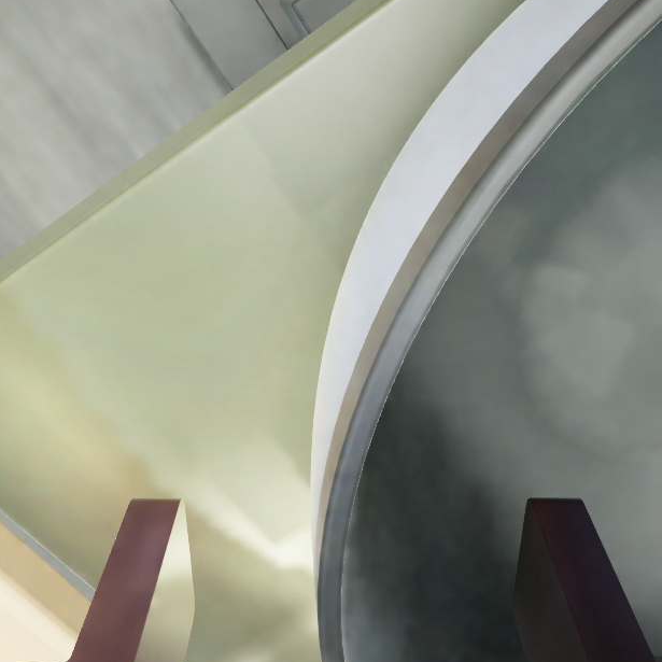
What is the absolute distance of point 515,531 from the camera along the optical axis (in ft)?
0.576

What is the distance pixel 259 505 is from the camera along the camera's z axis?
174 mm

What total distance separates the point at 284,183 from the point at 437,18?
4.0cm

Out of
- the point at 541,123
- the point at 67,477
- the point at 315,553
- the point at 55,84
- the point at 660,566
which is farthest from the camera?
the point at 55,84

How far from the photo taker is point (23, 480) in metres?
0.160

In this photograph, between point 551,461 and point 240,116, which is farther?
point 551,461

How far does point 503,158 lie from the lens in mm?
69

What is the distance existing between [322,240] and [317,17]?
23.33 inches

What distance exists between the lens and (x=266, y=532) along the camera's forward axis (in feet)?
0.583

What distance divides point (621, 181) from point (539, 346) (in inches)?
1.48

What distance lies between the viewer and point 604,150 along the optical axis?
147mm

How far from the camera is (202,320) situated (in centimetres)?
15.3

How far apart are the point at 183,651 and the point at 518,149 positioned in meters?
0.079

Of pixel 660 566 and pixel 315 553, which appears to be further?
pixel 660 566

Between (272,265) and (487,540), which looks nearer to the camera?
(272,265)

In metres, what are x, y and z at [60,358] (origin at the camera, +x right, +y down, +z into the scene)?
(-0.052, 0.005, 0.151)

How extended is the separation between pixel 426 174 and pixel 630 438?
0.121 m

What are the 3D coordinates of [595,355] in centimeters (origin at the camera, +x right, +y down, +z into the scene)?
(5.8, 0.5, 17.2)

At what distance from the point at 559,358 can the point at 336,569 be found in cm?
10.0

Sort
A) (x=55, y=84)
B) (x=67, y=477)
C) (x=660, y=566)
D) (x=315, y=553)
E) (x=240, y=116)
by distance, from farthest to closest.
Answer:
(x=55, y=84), (x=660, y=566), (x=67, y=477), (x=240, y=116), (x=315, y=553)

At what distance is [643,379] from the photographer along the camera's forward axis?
0.177m

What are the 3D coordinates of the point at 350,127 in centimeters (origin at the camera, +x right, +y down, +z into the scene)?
(0.4, -3.7, 14.3)

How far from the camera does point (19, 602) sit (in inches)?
7.82
